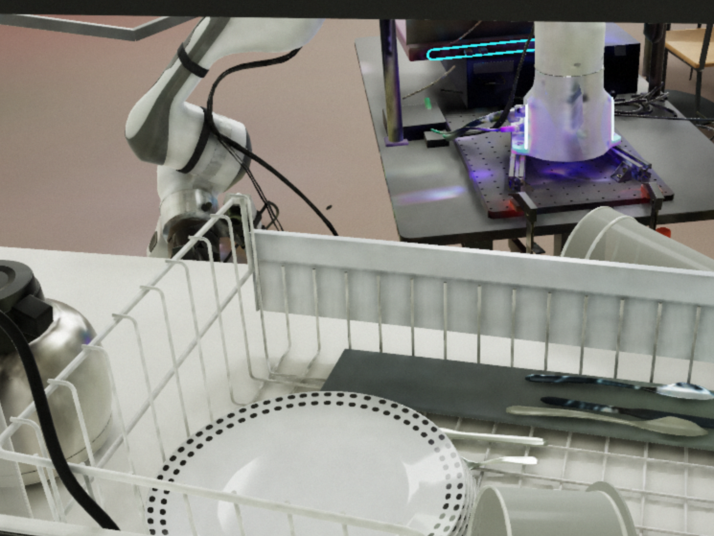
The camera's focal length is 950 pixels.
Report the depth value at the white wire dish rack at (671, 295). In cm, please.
around 88.0 centimeters
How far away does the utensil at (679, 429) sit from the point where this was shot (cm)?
around 85.6 centimeters
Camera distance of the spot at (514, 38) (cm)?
around 190.4 centimeters
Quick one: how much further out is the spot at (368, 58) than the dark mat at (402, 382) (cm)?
around 137.0 centimeters
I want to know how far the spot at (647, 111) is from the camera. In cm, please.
around 183.3 centimeters
